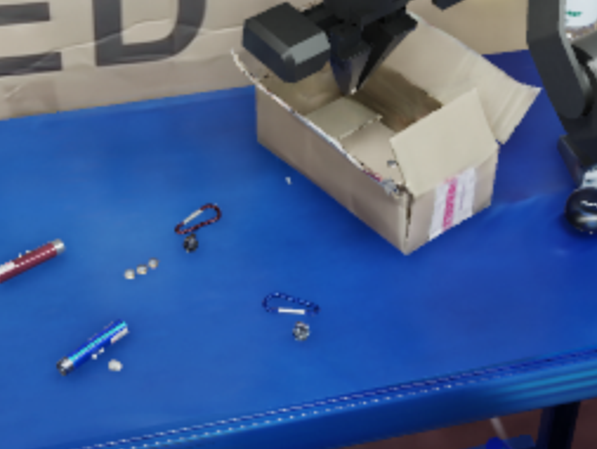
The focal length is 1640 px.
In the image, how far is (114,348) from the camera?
4.176 ft

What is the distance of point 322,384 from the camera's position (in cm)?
125.0

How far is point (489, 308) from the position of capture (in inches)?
51.71

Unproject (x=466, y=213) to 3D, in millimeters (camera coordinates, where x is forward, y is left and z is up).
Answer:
(1383, -142, 9)

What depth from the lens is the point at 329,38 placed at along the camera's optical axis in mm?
1237

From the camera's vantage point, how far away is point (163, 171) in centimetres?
142.7

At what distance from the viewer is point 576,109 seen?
1019mm

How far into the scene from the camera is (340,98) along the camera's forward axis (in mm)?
1498

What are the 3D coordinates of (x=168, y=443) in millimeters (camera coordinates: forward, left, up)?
(1206, 94, -158)

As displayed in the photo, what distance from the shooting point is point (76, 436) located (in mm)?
1209

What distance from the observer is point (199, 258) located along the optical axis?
1.348 meters

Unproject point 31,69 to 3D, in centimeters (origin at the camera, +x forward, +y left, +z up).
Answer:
(144.9, 23.4, 13.6)
